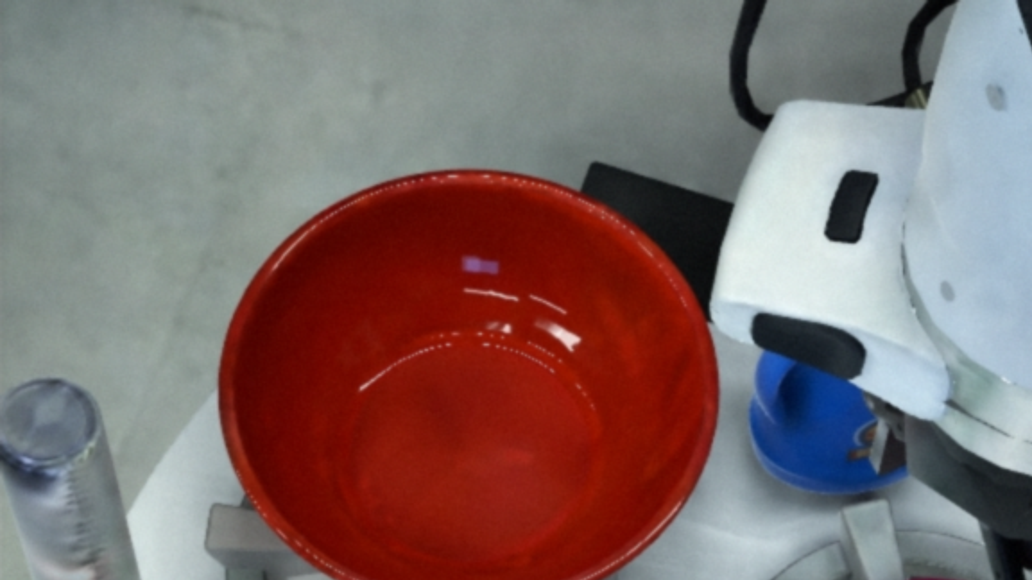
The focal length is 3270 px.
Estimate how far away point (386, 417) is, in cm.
109.5
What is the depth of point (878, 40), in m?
1.729
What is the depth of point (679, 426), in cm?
106.2
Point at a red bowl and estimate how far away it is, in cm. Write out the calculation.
Position in the image: (364, 394)
Endpoints: (218, 392), (719, 392)
Size in pixels = 719 - 218 = 501 px
Physical size ≈ 16.0 cm
Depth = focal length * physical size / size in pixels = 3270 * 16.0 / 501 = 104.4 cm
